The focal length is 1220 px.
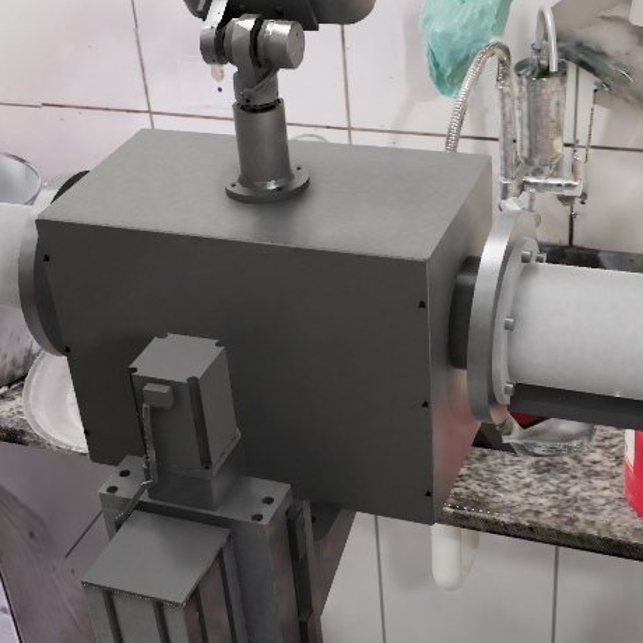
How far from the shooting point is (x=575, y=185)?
1.61m

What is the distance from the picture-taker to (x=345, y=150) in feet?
3.33

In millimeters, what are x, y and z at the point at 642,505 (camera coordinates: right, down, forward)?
(346, 198, 1308)

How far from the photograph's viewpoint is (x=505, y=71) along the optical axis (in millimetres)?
1491

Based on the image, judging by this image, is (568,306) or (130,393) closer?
(568,306)

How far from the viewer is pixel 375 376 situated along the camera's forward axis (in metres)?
0.91

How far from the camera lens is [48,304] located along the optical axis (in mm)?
1029

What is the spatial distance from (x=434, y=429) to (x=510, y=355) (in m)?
0.08

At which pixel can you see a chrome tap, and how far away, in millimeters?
(547, 76), 1522 millimeters

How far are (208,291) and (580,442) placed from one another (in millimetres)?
860

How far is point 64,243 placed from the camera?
3.131 ft

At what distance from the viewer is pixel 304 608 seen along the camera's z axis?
0.97m

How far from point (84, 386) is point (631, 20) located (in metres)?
0.86

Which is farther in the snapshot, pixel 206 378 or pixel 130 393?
pixel 130 393

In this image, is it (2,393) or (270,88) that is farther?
(2,393)

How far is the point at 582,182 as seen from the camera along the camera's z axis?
1622 millimetres

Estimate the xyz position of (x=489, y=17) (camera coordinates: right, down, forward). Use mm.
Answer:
(203, -365, 1497)

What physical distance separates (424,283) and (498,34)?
0.75m
